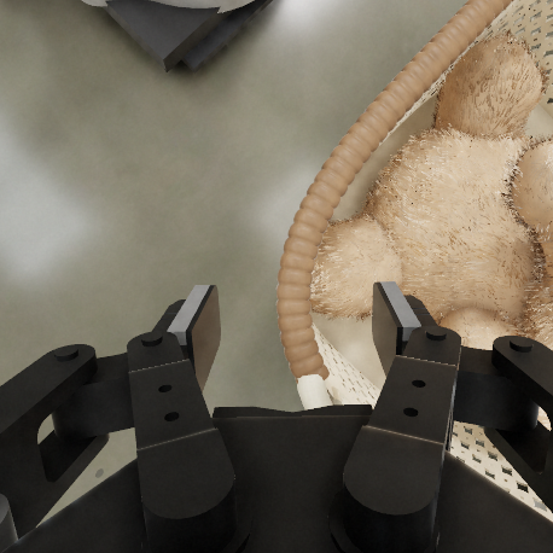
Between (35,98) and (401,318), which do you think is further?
(35,98)

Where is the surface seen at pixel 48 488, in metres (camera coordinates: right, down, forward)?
(-0.046, 0.043, 0.100)

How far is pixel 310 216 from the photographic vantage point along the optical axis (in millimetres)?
176

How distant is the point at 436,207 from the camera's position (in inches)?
9.93

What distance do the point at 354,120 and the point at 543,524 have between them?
307mm

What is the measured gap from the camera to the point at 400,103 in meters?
0.178

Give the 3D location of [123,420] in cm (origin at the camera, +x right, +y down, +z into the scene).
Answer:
(-3.6, 3.4, 11.5)

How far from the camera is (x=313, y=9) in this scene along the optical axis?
32.2 centimetres

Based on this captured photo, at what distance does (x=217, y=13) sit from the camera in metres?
0.289

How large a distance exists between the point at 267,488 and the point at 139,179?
0.915 feet

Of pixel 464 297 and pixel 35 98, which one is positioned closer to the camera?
pixel 464 297

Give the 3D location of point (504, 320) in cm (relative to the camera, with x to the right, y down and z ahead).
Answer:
(12.8, 2.4, 25.5)

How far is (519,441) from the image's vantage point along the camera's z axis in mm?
105

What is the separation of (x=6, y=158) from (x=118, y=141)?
0.232 ft

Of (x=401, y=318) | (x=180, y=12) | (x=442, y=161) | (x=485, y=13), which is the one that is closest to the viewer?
(x=401, y=318)

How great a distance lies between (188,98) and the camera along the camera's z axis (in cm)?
31.7

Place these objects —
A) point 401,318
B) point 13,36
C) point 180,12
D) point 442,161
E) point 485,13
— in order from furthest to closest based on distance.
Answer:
point 13,36 → point 180,12 → point 442,161 → point 485,13 → point 401,318

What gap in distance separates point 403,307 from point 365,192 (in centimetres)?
21.1

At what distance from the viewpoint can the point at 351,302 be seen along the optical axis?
0.265m

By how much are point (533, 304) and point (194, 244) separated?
0.215 m

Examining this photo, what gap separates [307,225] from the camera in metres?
0.177

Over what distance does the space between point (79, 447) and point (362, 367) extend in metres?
0.247

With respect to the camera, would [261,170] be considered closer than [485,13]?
No
